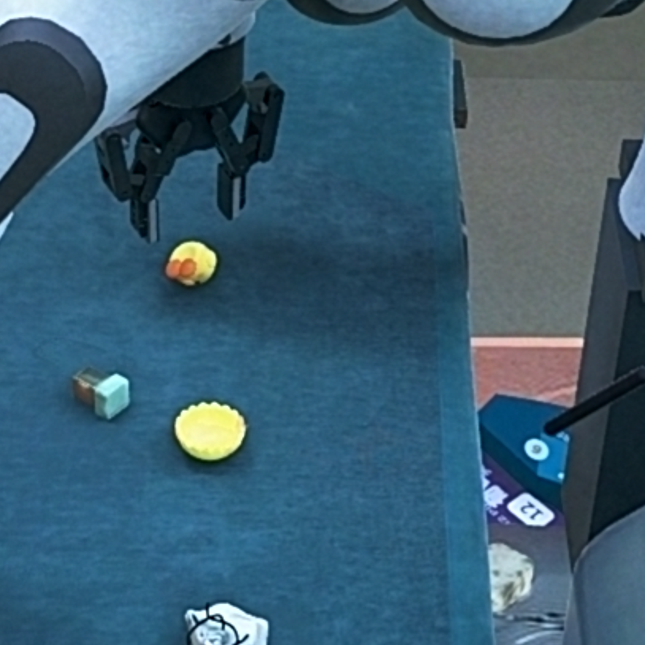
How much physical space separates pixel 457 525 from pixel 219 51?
346 mm

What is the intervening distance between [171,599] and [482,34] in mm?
581

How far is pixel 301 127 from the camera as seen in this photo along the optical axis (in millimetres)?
1850

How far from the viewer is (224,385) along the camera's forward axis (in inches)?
63.11

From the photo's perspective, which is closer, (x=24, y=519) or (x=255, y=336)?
(x=24, y=519)

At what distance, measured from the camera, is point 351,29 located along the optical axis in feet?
6.450

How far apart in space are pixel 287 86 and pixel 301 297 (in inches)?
10.76

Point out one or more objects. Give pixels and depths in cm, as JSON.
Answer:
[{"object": "yellow scalloped dish", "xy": [214, 439], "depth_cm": 155.5}, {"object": "white pouch", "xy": [225, 636], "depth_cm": 138.5}, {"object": "yellow toy duck", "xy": [192, 270], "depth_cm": 166.6}]

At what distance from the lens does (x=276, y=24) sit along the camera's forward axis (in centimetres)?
196.7

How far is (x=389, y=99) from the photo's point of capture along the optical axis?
1.887 meters

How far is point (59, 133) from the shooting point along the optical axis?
1049 millimetres

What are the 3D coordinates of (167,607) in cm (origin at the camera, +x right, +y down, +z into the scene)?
(-9.6, 17.5, 143.7)

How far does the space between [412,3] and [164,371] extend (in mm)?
685

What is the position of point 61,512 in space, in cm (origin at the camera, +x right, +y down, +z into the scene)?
(-16.8, 12.2, 149.9)

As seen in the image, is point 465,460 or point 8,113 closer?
point 8,113

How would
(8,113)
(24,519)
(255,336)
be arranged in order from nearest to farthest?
(8,113) < (24,519) < (255,336)

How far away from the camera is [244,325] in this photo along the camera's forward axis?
1.655m

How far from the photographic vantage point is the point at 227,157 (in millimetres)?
1629
